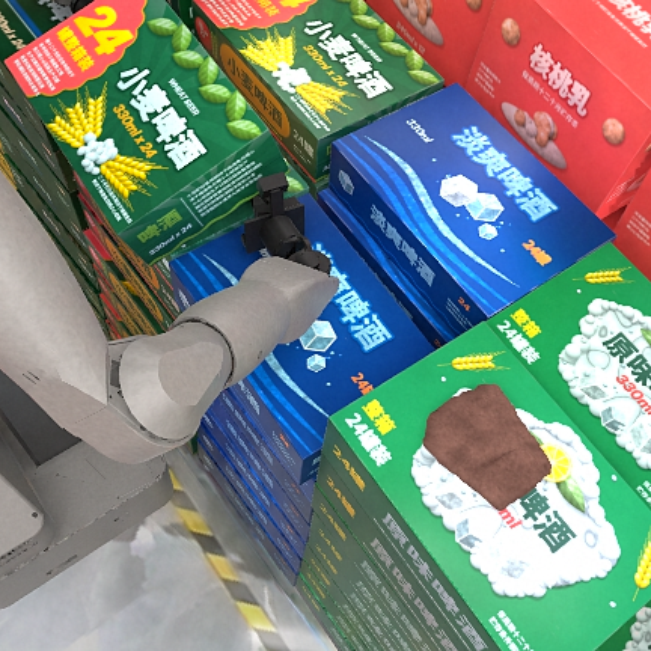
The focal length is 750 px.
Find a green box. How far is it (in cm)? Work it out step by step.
Position in the image: (492, 568)
Endpoints: (384, 382), (608, 637)
Span in the image = √((608 - 384)² + (637 - 382)²) = 339 px
Physical span ≈ 40.6 cm
Depth = focal length × physical span / span in the image = 750 × 40.6 / 339 = 89.8 cm
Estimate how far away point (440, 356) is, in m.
1.032
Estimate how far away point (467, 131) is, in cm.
127.1
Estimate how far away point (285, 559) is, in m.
1.702
